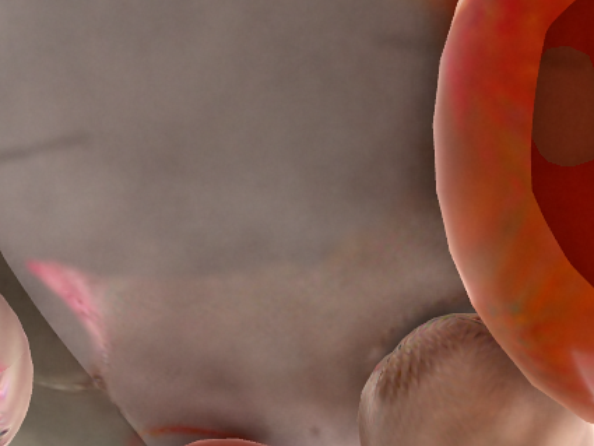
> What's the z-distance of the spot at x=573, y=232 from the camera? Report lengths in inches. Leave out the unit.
1.8
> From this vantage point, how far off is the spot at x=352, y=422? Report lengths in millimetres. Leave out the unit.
77
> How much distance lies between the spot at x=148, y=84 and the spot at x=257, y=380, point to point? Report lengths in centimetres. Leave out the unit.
5.6
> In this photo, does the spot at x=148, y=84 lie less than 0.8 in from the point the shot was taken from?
nope
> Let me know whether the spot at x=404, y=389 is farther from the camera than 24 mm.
yep
